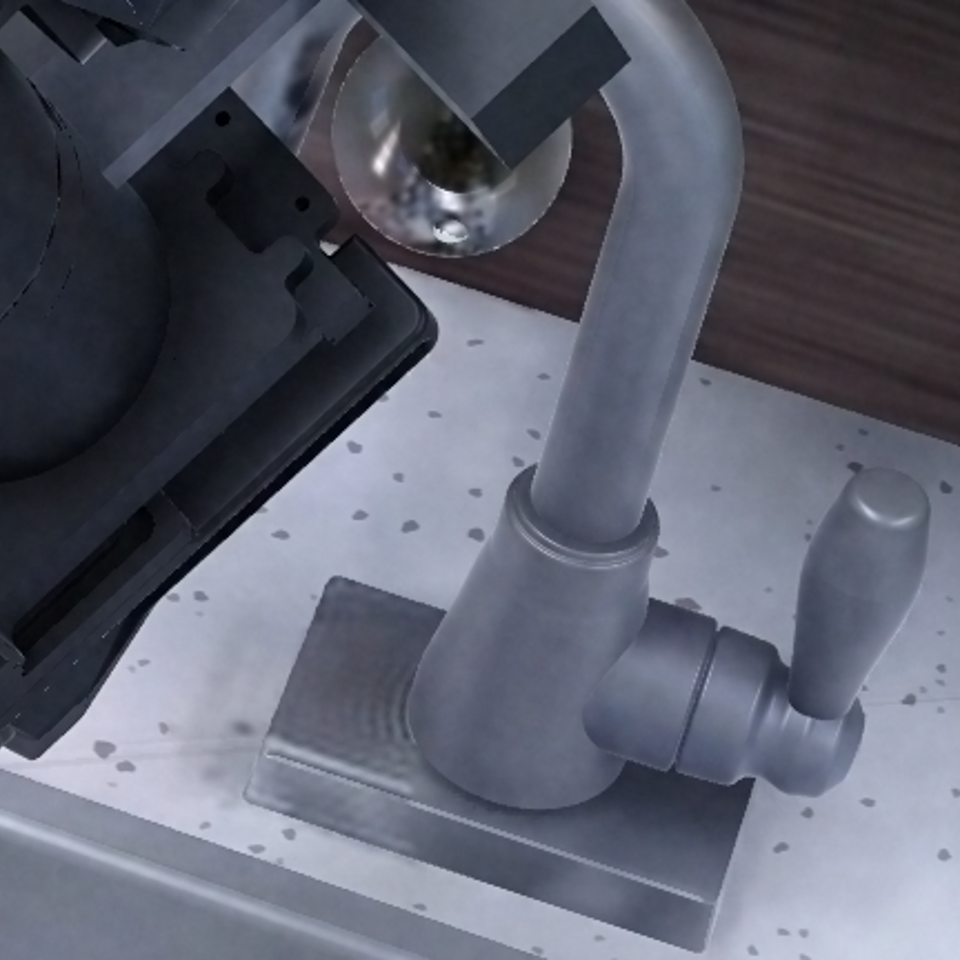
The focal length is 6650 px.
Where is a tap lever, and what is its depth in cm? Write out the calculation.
Location: (872, 556)
Endpoints: (802, 568), (905, 619)
Apparent size = √((905 − 802)² + (619 − 568)²) = 115 px
Physical size ≈ 2.1 cm
Distance from the camera = focal length × physical size ÷ apparent size = 6650 × 2.1 ÷ 115 = 121.4 cm
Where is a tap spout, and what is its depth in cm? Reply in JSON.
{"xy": [614, 463], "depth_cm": 120.4}
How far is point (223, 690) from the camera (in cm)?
128.2
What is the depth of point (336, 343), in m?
1.036
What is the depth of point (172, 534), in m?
1.037
